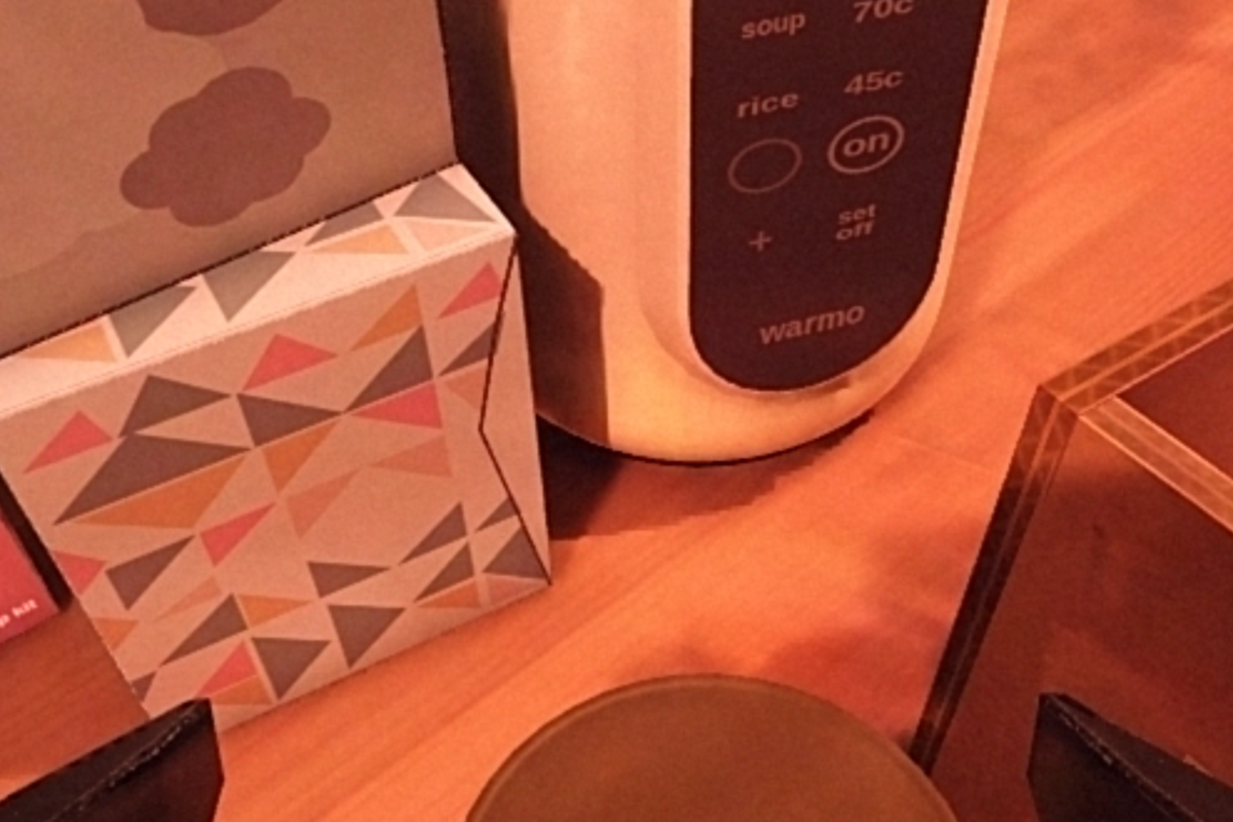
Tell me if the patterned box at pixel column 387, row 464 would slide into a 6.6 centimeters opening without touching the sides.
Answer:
no
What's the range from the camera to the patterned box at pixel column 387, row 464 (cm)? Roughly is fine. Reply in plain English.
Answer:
The camera sees the patterned box at pixel column 387, row 464 at a depth of 29 centimeters.
